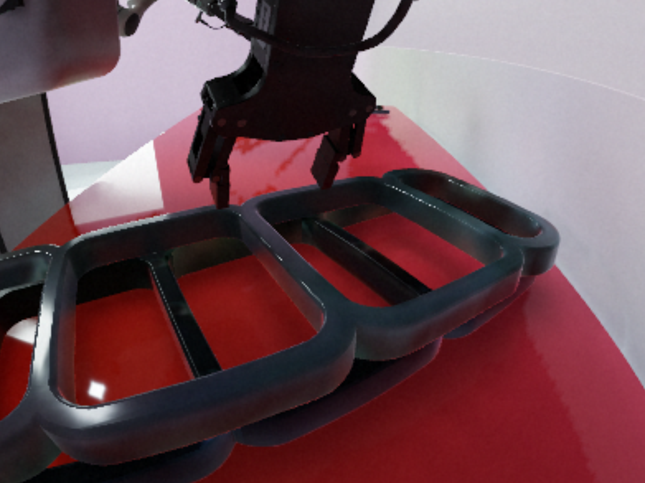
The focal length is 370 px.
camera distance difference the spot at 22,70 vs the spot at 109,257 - 1.7 inches
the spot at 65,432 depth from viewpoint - 3.8 inches
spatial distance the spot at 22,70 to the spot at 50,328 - 13.2 inches
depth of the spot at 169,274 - 9.2 inches
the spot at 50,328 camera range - 5.6 inches
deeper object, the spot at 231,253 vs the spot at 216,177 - the spot at 231,253
